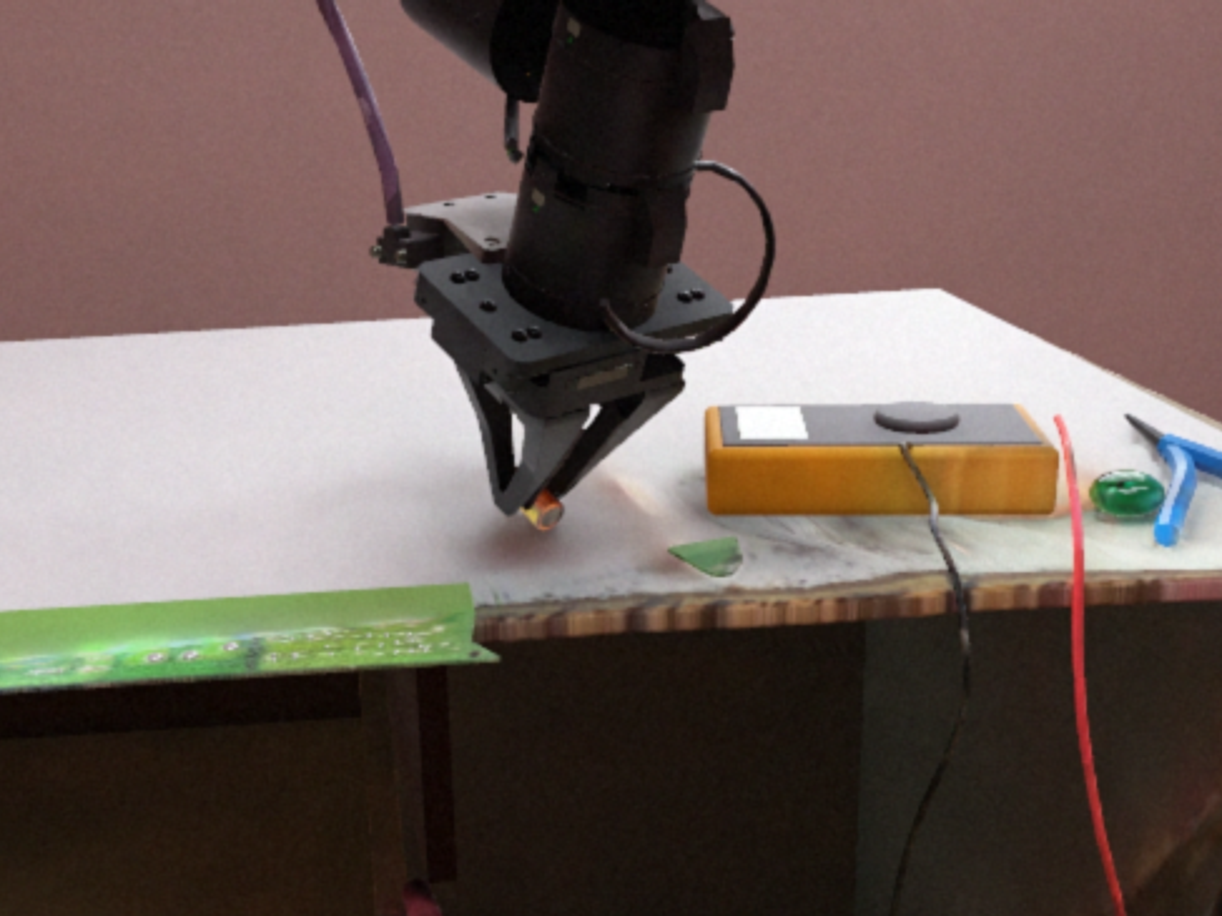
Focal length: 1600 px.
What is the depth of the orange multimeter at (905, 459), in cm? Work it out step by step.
True size ≈ 13.4 cm
Endpoints: (705, 459), (1058, 459)
Size in the image = 1058 - 705 = 353 px
Distance from the camera = focal length * true size / size in the image = 1600 * 13.4 / 353 = 60.7 cm
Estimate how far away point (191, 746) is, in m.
0.880
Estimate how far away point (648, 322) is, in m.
0.564
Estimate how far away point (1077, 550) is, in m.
0.554
